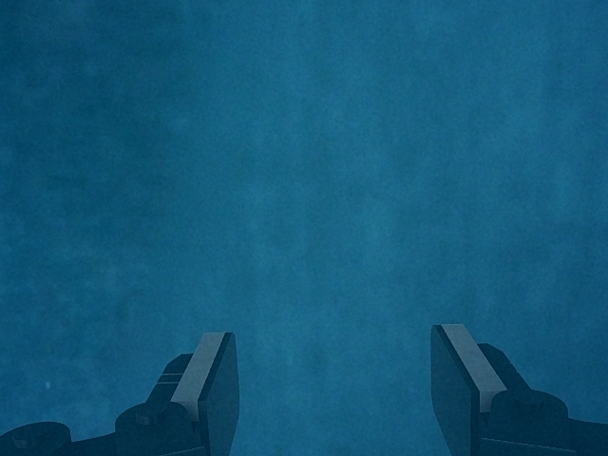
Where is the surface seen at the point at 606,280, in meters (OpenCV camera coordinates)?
(0.149, 0.026, 0.315)

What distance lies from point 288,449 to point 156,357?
0.087 metres

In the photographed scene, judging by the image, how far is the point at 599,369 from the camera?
0.327 metres

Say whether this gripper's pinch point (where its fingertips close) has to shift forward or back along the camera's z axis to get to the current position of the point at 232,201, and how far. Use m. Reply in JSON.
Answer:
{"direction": "forward", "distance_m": 0.166}

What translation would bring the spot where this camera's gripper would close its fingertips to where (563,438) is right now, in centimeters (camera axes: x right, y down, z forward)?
(3.2, -0.2, -5.3)

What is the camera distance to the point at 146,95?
30.4 centimetres

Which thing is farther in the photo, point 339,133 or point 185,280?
point 185,280

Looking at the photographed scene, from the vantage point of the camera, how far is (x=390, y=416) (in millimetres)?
339

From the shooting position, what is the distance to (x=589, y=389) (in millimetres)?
330

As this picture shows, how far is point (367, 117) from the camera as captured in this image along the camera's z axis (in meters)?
0.302

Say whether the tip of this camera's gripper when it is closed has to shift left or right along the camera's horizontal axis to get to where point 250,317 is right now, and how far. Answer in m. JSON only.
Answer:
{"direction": "left", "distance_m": 0.035}

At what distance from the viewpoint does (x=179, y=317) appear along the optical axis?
1.086ft

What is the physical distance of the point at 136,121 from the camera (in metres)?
0.307

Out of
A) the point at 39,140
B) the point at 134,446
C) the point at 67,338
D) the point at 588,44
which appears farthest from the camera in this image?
the point at 67,338

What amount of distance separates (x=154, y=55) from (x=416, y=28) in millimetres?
122

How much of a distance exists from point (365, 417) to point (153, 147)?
6.99 inches

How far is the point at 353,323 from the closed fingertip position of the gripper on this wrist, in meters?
0.180

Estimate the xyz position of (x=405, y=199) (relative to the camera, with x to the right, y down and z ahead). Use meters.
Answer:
(0.049, -0.014, 0.310)

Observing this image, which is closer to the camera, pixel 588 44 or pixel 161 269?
pixel 588 44

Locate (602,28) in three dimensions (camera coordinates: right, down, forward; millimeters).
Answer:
(134, -89, 287)

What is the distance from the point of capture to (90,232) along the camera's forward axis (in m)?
0.322

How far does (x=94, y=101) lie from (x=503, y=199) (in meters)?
0.202

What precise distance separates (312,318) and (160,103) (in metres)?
0.131

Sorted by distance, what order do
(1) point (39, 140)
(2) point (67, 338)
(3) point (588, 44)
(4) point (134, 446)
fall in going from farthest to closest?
(2) point (67, 338) > (1) point (39, 140) > (3) point (588, 44) > (4) point (134, 446)

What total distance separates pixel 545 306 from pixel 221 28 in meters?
0.208

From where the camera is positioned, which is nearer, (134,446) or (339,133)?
(134,446)

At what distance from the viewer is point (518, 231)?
0.311m
